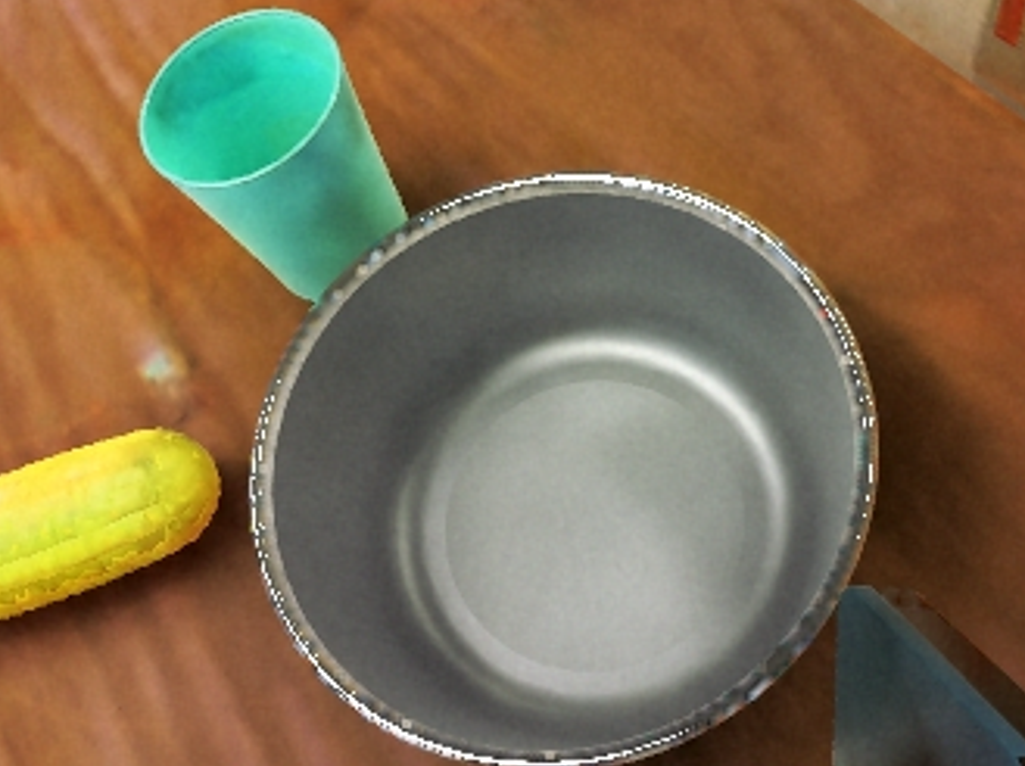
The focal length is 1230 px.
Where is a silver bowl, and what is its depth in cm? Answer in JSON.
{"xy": [509, 586], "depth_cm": 26.8}
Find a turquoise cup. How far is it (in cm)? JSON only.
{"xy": [278, 185], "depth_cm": 26.9}
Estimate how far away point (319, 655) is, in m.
0.223
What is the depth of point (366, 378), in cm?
27.8
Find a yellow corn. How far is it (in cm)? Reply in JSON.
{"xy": [85, 499], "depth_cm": 28.0}
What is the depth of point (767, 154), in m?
0.303
